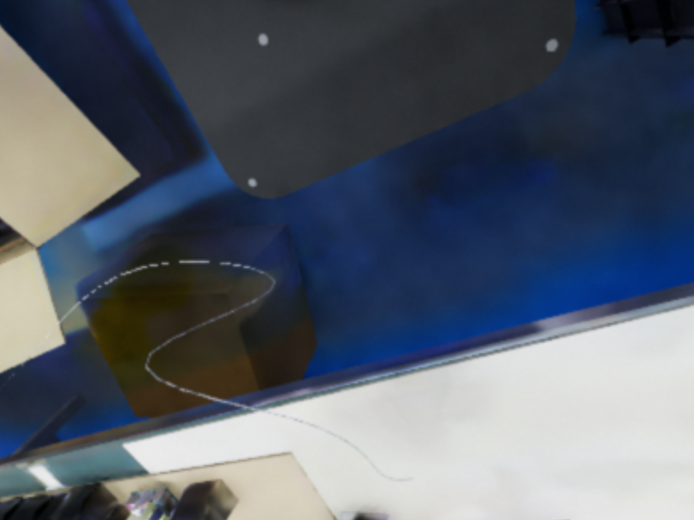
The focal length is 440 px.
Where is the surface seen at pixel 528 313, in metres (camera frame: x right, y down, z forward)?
(0.449, 0.133, 1.062)

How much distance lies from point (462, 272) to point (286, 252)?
427mm

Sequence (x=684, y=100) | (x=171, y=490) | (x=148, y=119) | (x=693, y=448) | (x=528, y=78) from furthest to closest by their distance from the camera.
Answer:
1. (x=148, y=119)
2. (x=684, y=100)
3. (x=528, y=78)
4. (x=171, y=490)
5. (x=693, y=448)

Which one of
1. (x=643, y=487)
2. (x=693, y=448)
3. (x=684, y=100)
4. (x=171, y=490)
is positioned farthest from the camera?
(x=684, y=100)

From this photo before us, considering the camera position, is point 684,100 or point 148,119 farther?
point 148,119

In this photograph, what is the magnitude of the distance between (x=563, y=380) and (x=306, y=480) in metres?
0.216

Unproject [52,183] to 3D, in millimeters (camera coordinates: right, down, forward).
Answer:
(-472, -121, 722)

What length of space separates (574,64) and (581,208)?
28.7 centimetres

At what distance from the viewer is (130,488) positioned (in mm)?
412

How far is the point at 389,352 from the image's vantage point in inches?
47.57

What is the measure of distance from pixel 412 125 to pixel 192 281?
0.522 meters

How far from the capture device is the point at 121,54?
100.2 centimetres

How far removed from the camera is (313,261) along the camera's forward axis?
44.56 inches

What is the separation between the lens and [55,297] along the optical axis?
4.582ft

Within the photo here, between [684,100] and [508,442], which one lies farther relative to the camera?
[684,100]

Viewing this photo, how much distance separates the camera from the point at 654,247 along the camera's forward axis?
0.928m

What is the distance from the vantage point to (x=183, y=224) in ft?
3.833

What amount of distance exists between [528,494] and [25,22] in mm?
1309

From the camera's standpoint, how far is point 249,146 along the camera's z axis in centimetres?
63.1

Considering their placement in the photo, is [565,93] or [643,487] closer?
[643,487]

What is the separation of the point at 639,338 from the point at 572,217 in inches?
31.00

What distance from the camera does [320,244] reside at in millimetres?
1104

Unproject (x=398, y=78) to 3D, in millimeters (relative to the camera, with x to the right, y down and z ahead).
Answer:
(65, -223, 548)
